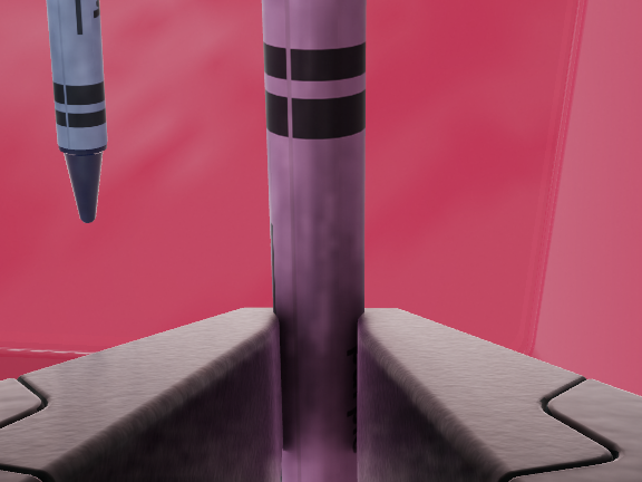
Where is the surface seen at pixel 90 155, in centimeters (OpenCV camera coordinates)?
(-3.9, -1.4, 15.6)

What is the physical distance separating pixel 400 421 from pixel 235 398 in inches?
0.51

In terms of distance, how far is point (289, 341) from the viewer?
0.08 metres

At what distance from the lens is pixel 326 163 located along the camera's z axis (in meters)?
0.07

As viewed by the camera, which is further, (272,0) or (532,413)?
(272,0)

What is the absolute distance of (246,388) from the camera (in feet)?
0.21

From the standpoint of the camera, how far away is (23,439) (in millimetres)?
39

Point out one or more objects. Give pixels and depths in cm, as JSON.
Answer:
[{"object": "blue crayon", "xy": [71, 98], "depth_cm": 15.1}]

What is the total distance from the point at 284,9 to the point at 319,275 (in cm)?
2.2

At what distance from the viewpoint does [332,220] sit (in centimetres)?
7.5

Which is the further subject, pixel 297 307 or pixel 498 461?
pixel 297 307

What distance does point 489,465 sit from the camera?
3.6 cm

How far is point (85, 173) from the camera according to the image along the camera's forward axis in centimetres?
15.7

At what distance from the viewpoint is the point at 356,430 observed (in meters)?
0.09

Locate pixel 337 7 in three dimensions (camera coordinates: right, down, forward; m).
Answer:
(0.001, -0.018, 0.069)

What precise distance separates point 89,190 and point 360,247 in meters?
0.09

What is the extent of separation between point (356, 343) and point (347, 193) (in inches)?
0.57
